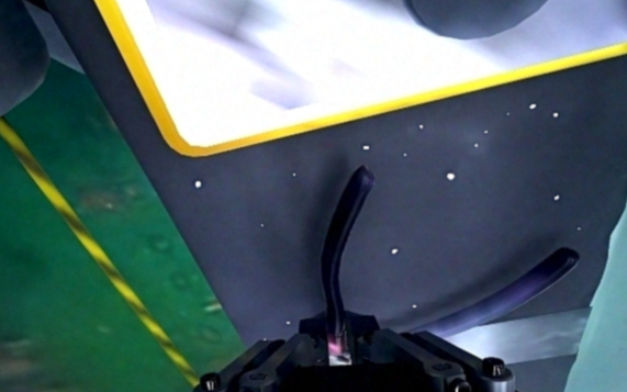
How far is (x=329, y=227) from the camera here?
0.186 meters

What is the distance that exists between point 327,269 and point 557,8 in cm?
12.9

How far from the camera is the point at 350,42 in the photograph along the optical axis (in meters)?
0.124

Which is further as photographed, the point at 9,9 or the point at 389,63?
the point at 9,9

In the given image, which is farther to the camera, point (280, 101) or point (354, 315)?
point (354, 315)

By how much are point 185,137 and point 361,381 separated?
9.4cm

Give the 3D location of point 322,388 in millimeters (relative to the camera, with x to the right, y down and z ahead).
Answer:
(3, 57, 122)

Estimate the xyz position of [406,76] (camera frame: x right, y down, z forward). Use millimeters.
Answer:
(28, -36, 131)

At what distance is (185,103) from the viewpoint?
0.430ft

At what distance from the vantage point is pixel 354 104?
13.5 centimetres

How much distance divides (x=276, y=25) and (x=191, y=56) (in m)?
0.026

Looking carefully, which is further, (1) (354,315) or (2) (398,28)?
(1) (354,315)

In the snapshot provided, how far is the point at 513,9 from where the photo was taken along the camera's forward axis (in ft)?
0.381

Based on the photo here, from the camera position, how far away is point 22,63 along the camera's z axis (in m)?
0.176

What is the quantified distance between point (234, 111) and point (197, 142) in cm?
1.7

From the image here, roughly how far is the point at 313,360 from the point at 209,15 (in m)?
0.118

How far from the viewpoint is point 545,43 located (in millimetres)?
128

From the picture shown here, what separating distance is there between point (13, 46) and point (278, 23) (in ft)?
0.408

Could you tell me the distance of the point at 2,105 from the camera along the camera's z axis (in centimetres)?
16.9

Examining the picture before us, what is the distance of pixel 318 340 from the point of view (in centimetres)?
16.0

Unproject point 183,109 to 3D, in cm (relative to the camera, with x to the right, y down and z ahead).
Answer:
(-4.0, -2.7, 13.2)
